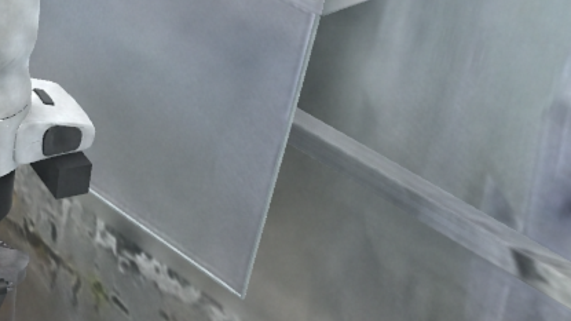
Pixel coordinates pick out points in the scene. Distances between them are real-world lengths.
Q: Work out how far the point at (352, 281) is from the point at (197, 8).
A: 0.256 m
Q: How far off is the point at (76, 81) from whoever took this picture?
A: 0.919 m
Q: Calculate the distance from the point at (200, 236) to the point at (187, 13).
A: 0.177 m
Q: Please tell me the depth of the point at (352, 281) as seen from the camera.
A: 0.894 m
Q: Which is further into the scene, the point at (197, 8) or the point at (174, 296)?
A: the point at (174, 296)
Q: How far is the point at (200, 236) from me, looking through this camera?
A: 0.869 m
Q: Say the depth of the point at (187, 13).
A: 0.822 m
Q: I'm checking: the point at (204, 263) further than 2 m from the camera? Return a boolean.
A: false
